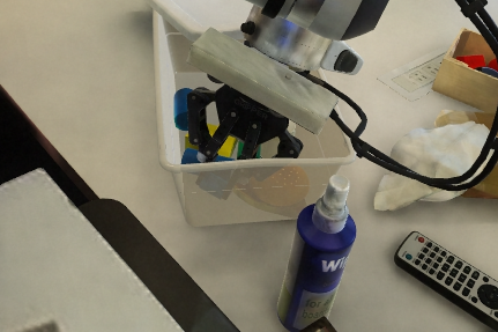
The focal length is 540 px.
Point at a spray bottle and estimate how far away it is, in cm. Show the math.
Pixel: (313, 256)
Edge pixels: (287, 263), (340, 279)
Apparent size = √((340 - 287)² + (279 - 263)²) = 55 px
True size ≈ 4.9 cm
Distance from the camera = focal length · true size / apparent size = 540 · 4.9 / 55 = 48.1 cm
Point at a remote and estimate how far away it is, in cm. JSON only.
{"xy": [433, 266], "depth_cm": 58.5}
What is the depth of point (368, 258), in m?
0.606
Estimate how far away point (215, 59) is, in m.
0.460
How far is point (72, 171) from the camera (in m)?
0.648
